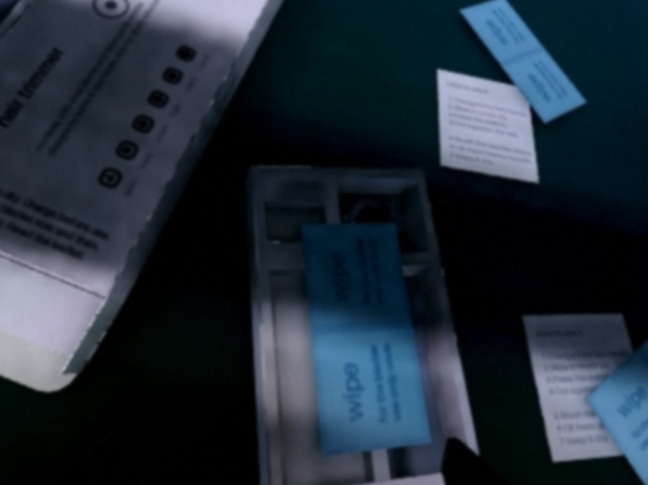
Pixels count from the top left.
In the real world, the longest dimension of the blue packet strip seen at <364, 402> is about 10.5 cm.
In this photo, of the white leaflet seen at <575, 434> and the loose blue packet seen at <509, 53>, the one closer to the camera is the white leaflet.
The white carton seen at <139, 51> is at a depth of 20.5 cm.
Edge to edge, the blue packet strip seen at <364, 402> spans 5.1 cm.
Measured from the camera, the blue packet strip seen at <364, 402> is 17.8 cm away.
